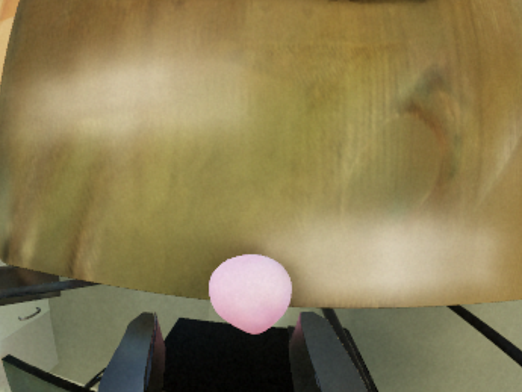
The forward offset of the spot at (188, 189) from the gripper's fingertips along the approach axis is eight centimetres.
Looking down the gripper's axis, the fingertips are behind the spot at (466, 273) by three centimetres.
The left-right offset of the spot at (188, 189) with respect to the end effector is two centimetres left.
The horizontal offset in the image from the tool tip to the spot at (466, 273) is sixteen centimetres right.
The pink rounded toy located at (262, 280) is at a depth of thirteen centimetres.
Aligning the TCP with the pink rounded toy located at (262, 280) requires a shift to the right.
